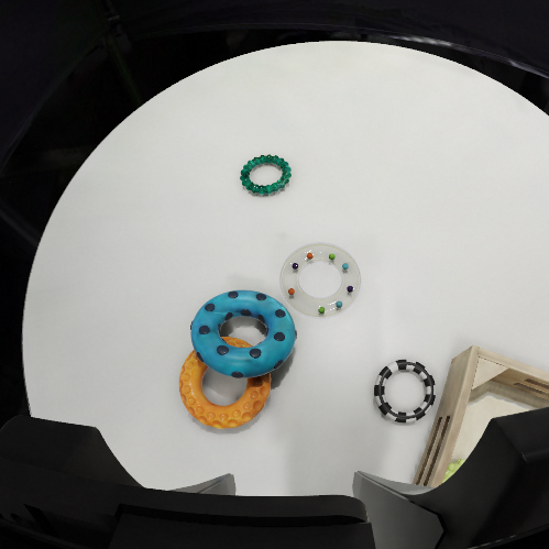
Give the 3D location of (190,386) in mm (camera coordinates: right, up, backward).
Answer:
(-77, -103, -310)

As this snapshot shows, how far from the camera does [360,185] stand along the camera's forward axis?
1.381 ft

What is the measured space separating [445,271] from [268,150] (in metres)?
0.273

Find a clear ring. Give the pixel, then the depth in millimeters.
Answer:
(318,254), 362 millimeters

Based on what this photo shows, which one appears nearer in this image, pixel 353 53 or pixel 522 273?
pixel 522 273

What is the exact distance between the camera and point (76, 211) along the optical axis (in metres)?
0.461

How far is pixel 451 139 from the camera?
44.6 centimetres

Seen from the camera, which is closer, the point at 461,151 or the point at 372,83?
the point at 461,151

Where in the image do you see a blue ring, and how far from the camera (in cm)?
(281, 344), 30.1 cm

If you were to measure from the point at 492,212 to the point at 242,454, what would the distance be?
0.399 m

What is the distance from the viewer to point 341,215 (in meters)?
0.404

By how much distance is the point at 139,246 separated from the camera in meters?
0.417

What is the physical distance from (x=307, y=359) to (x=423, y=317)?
0.126 meters

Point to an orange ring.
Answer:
(194, 395)

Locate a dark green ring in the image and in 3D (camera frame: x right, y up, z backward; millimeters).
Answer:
[271, 187], at (-4, 104, -419)

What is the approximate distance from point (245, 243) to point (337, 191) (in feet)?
0.418

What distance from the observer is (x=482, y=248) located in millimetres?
366

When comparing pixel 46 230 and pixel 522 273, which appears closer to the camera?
pixel 522 273

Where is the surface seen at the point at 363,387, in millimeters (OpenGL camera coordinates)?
(84, -106, -317)

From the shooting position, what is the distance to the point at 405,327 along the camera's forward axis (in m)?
0.338

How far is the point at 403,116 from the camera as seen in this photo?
0.474 meters
